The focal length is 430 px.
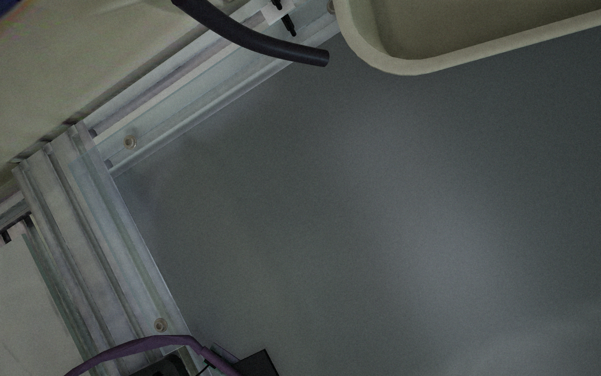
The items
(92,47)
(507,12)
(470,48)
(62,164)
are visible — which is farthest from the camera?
(62,164)

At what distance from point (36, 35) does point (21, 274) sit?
23.4 cm

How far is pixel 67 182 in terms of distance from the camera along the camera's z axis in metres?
0.386

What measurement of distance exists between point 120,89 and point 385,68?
10.00 inches

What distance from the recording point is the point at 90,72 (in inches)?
12.79

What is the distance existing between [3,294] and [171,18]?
297 millimetres

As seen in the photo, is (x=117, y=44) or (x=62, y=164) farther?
(x=62, y=164)

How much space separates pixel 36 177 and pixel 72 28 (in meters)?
0.171

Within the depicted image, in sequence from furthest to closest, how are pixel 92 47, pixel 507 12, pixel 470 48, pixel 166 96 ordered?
pixel 166 96, pixel 92 47, pixel 507 12, pixel 470 48

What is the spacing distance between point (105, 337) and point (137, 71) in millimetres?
232

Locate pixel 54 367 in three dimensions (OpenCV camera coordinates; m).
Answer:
(-0.221, 0.161, 0.387)

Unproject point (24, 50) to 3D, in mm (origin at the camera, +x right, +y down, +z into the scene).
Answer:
(-171, -85, 266)

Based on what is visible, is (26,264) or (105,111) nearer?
(105,111)

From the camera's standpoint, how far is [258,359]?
330mm

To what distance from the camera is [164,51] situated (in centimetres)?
35.0

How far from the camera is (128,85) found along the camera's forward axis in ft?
1.219

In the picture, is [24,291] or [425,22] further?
[24,291]

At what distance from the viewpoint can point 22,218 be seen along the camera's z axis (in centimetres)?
39.7

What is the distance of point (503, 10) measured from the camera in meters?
0.278

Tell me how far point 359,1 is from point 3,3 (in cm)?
19.2

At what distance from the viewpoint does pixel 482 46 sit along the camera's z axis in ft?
0.662

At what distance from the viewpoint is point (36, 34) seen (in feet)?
0.851

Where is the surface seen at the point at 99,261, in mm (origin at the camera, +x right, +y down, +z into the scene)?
(-174, 63, 373)
